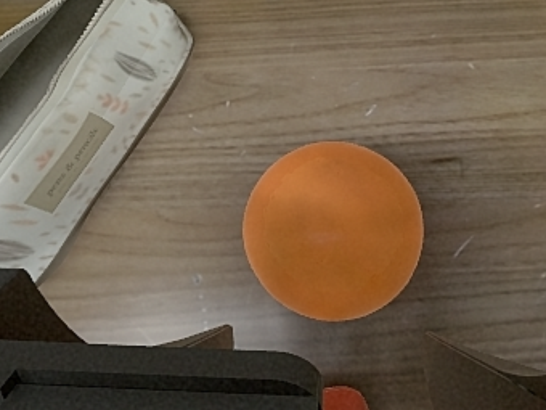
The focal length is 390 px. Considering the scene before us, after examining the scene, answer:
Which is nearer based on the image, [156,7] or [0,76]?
[156,7]

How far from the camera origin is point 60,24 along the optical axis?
245 millimetres

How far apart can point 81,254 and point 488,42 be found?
0.259 m

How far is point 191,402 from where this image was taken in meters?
0.041

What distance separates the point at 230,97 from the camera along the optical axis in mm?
226

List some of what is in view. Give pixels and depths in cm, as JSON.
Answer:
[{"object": "orange", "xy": [336, 254], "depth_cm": 13.6}, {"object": "white pencil case", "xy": [20, 196], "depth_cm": 19.7}]

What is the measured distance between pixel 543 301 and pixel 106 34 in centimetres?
26.1

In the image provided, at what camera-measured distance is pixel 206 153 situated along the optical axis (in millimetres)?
224

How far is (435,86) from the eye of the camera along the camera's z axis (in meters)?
0.209

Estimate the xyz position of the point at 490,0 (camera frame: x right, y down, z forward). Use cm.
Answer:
(13.6, -12.7, 20.9)

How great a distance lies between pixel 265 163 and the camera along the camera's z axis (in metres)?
0.218

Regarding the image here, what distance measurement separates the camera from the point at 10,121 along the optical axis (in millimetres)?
241

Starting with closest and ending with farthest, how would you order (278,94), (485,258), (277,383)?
(277,383) → (485,258) → (278,94)

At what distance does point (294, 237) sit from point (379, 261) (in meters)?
0.031

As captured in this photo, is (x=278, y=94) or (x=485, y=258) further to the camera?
(x=278, y=94)

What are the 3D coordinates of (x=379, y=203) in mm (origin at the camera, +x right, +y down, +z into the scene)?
(40, -2, 139)

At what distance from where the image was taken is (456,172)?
20.2 cm

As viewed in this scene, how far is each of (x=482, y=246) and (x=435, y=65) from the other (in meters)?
0.106
